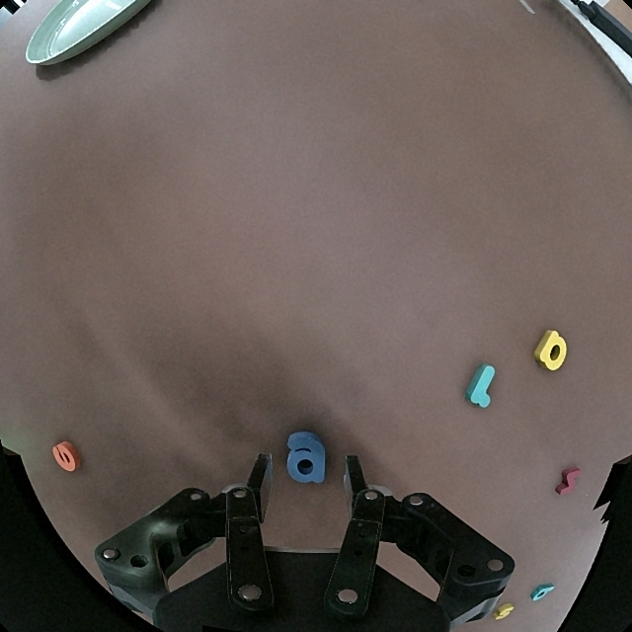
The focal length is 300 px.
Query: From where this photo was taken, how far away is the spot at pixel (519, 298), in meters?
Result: 0.175 meters
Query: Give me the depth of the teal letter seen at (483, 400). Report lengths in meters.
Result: 0.170 meters
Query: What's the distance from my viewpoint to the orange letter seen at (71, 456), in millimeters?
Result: 173 millimeters
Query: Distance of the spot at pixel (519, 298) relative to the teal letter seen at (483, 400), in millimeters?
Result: 73 millimeters
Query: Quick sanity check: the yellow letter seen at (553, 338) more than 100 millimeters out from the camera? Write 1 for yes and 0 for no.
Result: 1
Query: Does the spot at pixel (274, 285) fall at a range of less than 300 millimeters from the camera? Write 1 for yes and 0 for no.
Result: 1
